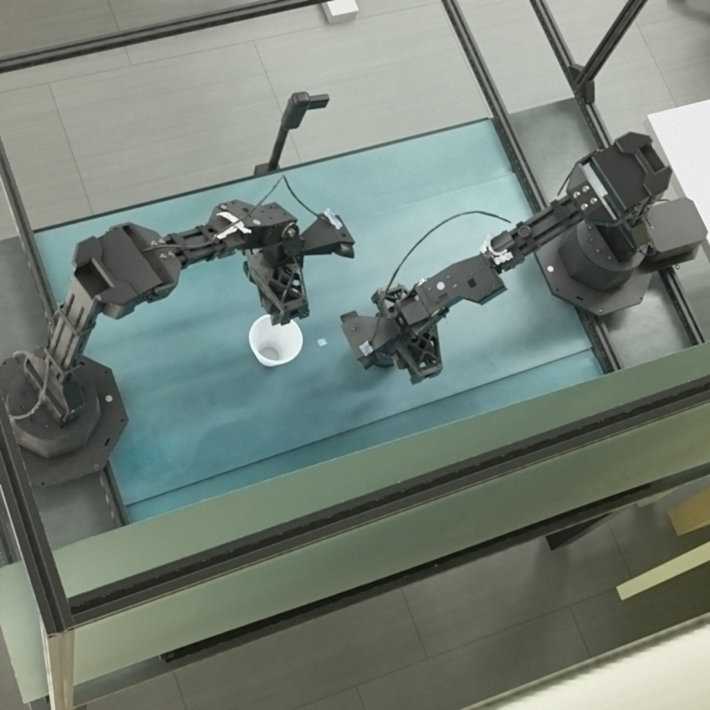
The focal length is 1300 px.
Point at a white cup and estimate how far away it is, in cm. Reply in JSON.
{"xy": [266, 335], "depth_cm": 204.8}
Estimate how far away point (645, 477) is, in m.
1.919
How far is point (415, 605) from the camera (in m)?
2.730
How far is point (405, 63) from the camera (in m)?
3.204
